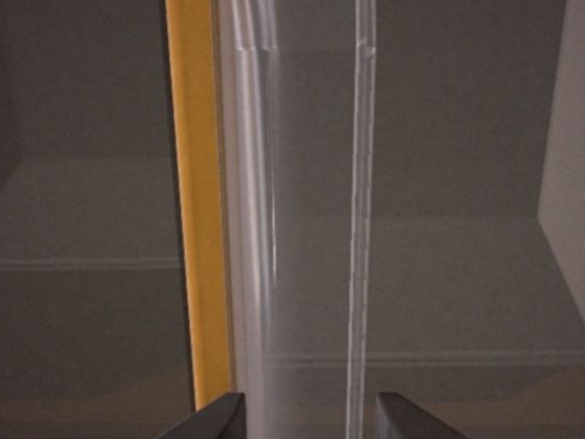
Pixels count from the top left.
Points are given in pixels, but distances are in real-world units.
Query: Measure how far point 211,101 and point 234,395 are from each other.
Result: around 5.5 centimeters
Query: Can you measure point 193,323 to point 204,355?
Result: around 0.7 centimeters
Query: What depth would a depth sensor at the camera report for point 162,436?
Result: around 8.9 centimeters
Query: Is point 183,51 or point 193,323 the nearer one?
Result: point 183,51
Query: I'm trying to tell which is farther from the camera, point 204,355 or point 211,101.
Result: point 204,355
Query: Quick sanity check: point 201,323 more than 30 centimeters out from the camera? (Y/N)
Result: N
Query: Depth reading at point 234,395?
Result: around 11.2 centimeters
